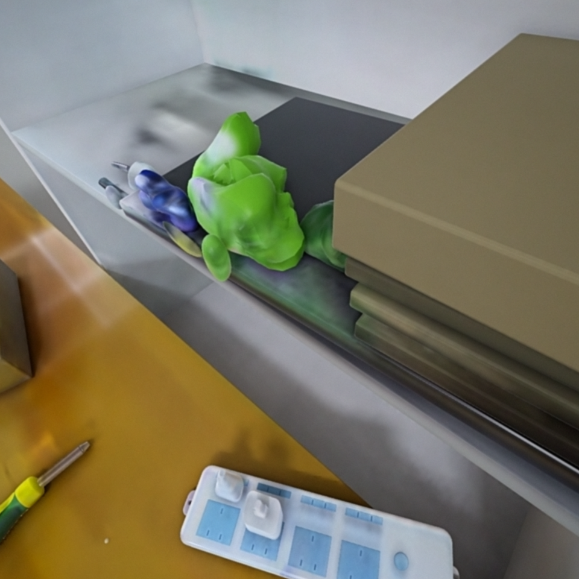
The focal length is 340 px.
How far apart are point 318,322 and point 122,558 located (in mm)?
324

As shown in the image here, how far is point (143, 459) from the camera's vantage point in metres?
0.388

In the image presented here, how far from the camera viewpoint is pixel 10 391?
453 mm

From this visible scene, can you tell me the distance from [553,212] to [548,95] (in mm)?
106

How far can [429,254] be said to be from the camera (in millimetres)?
131

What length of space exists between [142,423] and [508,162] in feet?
1.429

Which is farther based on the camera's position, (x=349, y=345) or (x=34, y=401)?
(x=34, y=401)

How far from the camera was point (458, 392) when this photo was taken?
0.507ft

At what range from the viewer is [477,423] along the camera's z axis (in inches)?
6.19

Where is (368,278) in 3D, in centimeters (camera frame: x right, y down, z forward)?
(3.8, -0.5, 16.4)

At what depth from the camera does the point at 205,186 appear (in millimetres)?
209

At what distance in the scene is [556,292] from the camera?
107 mm

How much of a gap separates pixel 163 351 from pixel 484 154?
441 mm

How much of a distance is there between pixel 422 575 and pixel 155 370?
1.174 ft

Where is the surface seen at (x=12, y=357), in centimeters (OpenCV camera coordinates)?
(-34.7, 8.6, 44.1)

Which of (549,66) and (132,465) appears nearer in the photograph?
(549,66)

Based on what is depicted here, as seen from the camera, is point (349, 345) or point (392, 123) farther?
point (392, 123)

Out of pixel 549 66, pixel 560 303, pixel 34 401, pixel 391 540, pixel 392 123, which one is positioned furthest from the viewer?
pixel 34 401

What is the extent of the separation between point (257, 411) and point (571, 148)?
0.374 metres

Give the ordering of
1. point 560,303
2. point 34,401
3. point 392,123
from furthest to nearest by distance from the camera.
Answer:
point 34,401, point 392,123, point 560,303

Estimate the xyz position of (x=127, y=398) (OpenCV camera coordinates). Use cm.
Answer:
(-20.1, 13.6, 43.4)

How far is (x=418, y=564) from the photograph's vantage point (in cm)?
28.9

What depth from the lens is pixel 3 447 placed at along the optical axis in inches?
16.05
